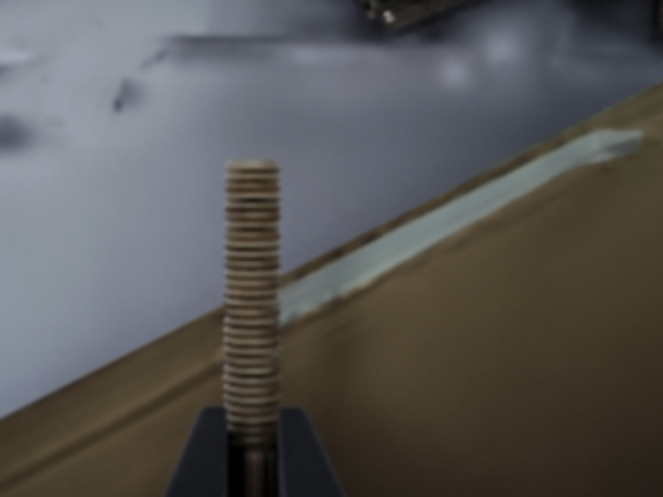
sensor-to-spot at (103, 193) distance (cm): 22.1
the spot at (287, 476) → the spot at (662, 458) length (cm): 8.7
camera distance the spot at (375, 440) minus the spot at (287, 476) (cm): 5.8
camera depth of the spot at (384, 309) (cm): 16.8
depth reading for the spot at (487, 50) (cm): 23.6
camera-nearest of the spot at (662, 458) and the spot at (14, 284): spot at (662, 458)
